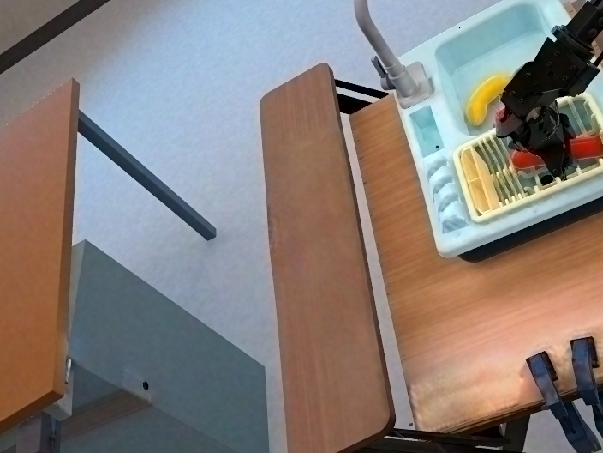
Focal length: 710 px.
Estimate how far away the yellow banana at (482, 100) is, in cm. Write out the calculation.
Real size ≈ 8.0 cm
Opposite edges: (469, 119), (500, 75)
Size in pixels = √((500 - 469)² + (119 - 75)²) = 54 px
Distance = focal length · real size / size in pixels = 710 · 8.0 / 54 = 105.2 cm
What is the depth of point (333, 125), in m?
1.066
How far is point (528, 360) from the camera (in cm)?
78.8
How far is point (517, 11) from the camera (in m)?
1.028
